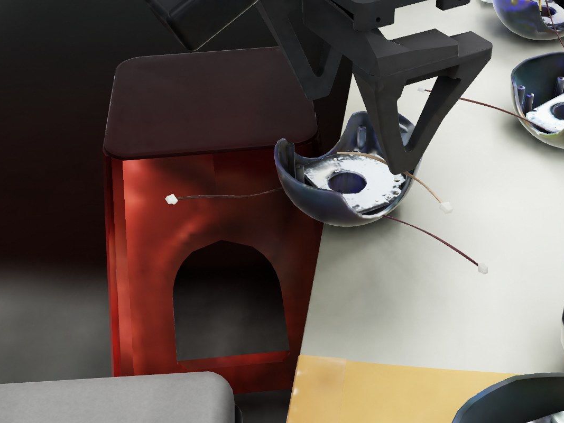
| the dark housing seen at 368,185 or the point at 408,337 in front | The point at 408,337. |
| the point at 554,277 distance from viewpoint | 435 mm. |
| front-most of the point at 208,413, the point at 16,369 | The point at 208,413. |
